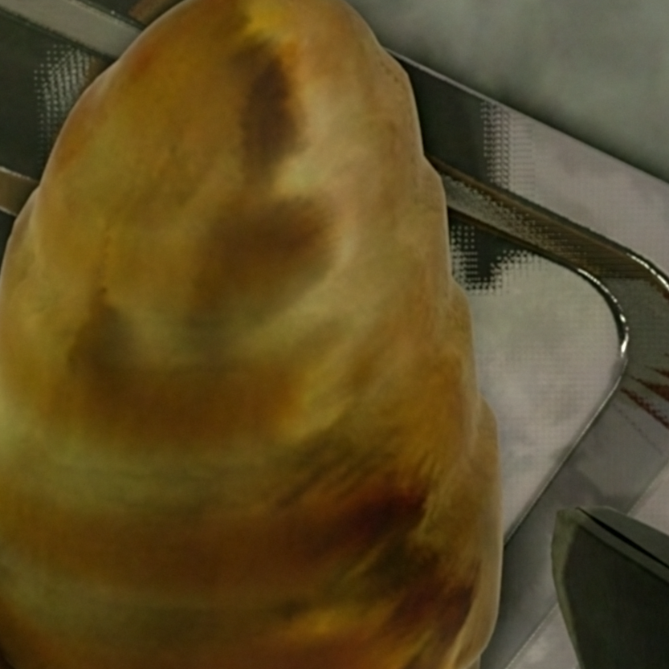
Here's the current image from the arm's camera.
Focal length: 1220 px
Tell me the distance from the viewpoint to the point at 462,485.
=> about 15.5 centimeters
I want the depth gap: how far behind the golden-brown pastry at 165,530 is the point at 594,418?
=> about 5.3 centimeters
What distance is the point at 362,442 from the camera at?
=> about 14.1 centimeters
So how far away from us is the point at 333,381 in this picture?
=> about 13.8 centimeters
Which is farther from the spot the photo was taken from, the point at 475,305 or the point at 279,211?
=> the point at 475,305
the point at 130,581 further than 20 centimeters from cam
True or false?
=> false
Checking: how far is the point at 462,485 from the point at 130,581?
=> about 4.3 centimeters
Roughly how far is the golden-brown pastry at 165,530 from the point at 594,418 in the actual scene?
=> about 8.1 centimeters
